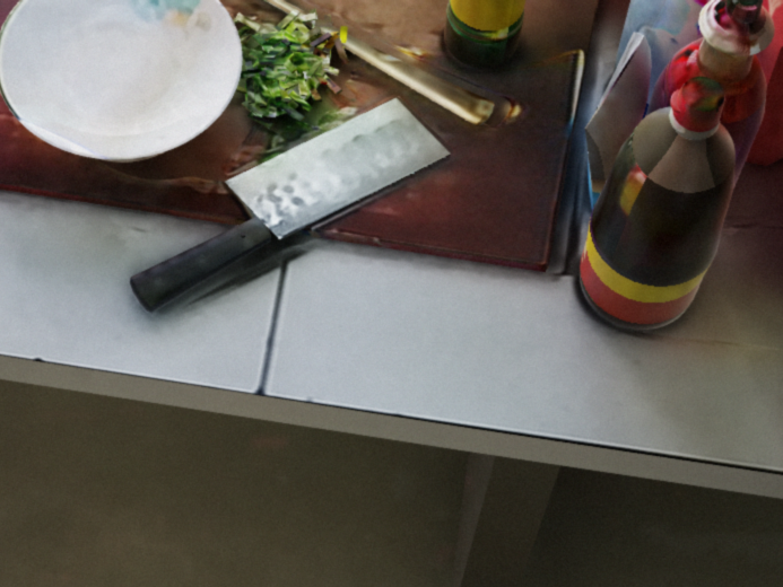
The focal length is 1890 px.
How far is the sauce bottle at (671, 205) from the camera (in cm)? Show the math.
Actual span ≈ 9.5 cm
Edges: (608, 176), (721, 228)
Span in pixels = √((721 − 608)² + (228 − 176)²) = 124 px
Distance from the camera = focal length × actual span ÷ span in pixels = 1890 × 9.5 ÷ 124 = 144.8 cm
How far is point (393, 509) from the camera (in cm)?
229.2
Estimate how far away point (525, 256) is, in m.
1.569
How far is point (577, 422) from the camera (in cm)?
151.1
